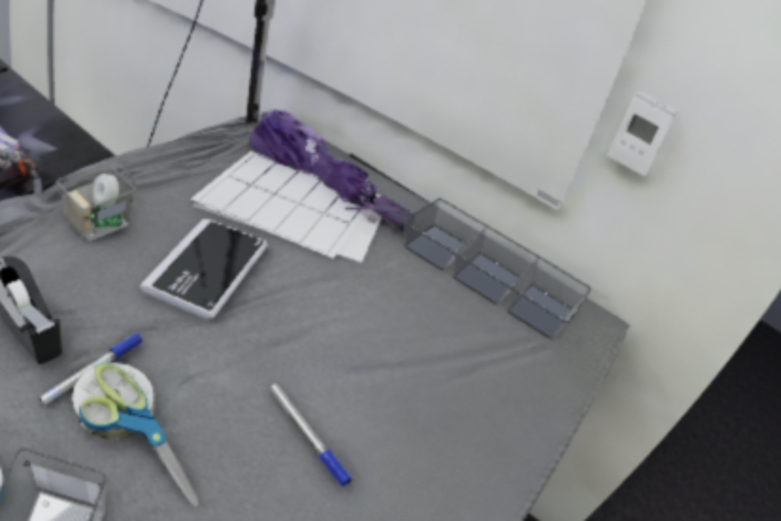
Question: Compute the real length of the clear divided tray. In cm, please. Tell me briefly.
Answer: It measures roughly 33.8 centimeters.

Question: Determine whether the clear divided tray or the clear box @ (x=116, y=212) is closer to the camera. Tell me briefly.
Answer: The clear box, it seems.

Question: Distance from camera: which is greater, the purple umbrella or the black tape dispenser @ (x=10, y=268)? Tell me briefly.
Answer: It would be the purple umbrella.

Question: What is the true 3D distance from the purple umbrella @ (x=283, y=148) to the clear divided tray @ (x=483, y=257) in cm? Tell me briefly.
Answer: Roughly 43.7 centimeters.

